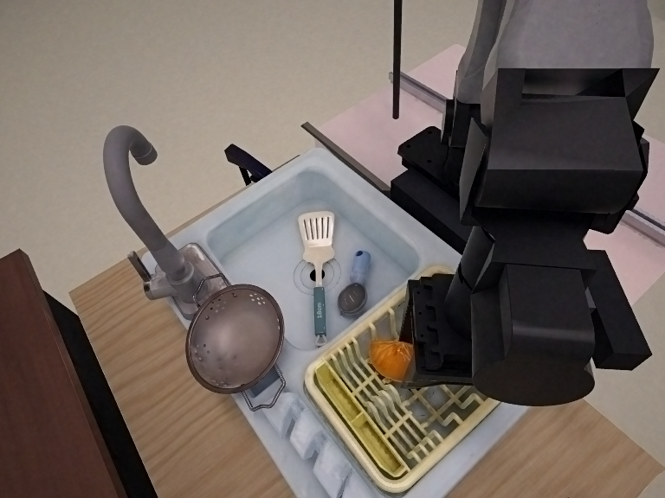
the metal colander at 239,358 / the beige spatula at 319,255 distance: 17.8 centimeters
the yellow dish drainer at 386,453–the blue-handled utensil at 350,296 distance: 17.7 centimeters
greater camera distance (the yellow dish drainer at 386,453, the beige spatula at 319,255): the beige spatula
